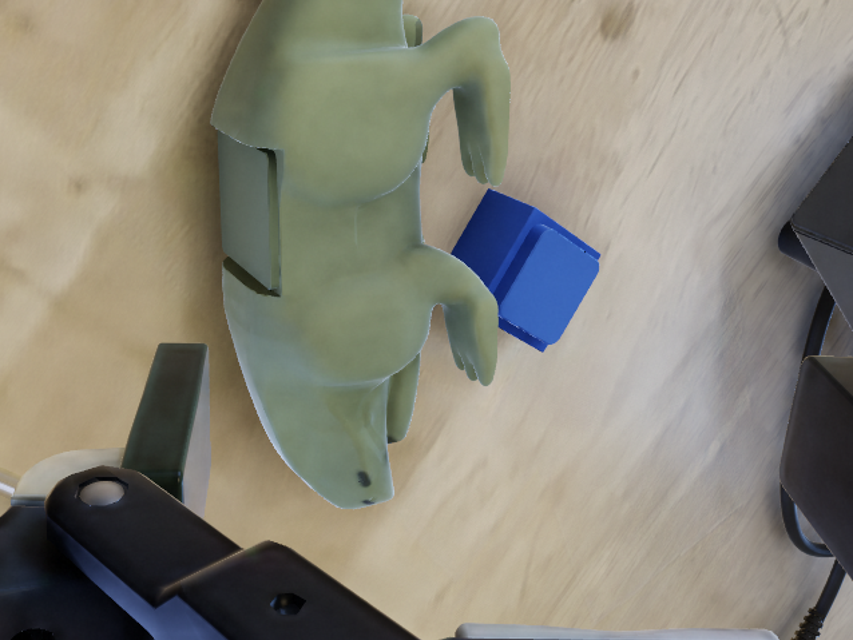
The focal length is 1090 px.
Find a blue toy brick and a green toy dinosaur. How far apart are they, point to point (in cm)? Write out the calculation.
Blue toy brick: at (503, 231), depth ≈ 28.8 cm
Green toy dinosaur: at (336, 362), depth ≈ 23.8 cm
Offset across the image ≈ 5.5 cm
Depth offset = 28.8 - 23.8 = 5.0 cm
Distance = √(offset across the image² + depth offset²) = √(5.5² + 5.0²) = 7.4 cm
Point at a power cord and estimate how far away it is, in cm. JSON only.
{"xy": [829, 588], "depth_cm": 46.2}
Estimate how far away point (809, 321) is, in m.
0.405
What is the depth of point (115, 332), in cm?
25.3
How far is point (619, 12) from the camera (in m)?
0.300
